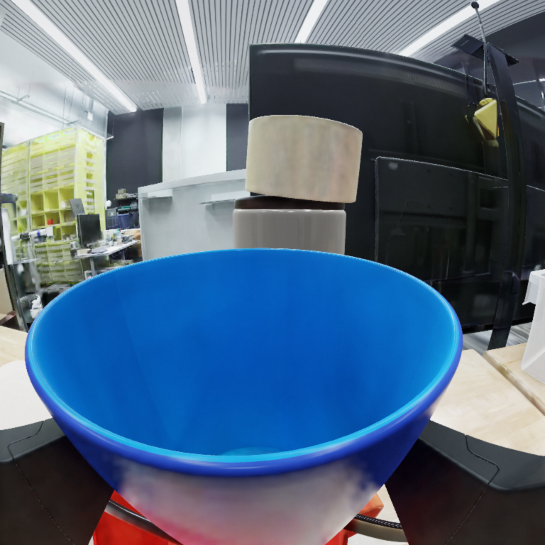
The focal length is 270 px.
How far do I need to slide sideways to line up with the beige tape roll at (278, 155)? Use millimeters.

Should be 10 mm right.

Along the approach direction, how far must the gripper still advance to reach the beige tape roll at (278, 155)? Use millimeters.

49 mm.

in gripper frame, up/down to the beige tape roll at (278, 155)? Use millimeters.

Roughly 97 mm up.

